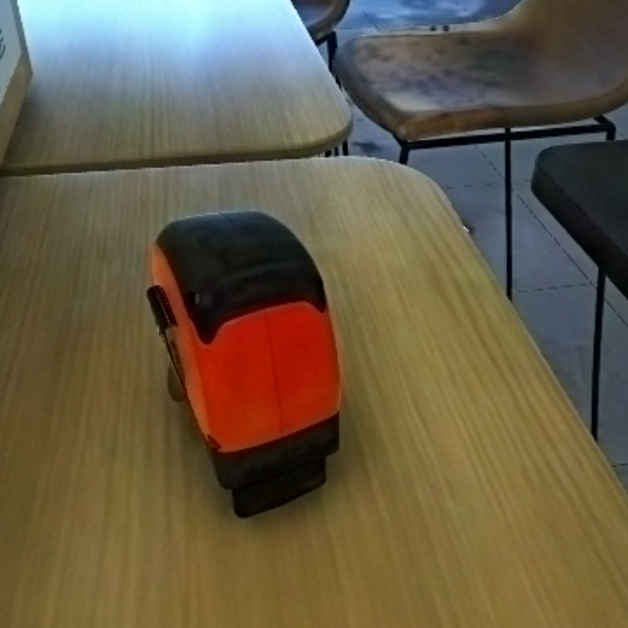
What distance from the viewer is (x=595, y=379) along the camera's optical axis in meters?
1.511

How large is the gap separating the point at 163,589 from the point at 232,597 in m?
0.020

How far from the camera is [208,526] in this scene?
0.231m

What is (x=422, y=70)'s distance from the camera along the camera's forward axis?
1272mm

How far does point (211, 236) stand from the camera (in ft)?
0.682

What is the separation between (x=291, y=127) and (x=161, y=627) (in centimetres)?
32.9

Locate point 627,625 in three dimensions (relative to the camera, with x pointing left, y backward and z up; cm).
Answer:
(-8.4, -20.7, -8.3)

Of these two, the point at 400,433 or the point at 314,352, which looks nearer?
the point at 314,352

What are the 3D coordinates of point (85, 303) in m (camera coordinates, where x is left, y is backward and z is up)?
(0.097, -0.317, 0.005)

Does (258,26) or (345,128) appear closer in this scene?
(345,128)

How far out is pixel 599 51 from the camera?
122.7 cm

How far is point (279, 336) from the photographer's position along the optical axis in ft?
0.671

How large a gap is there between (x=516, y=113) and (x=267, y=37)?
1.992 ft

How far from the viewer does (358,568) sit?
22.0 centimetres

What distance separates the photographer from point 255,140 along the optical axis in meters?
0.448

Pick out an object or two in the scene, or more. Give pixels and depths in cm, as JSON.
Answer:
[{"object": "seat", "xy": [602, 56], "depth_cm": 121.3}]

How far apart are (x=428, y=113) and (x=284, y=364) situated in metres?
0.965

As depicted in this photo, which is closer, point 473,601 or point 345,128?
point 473,601
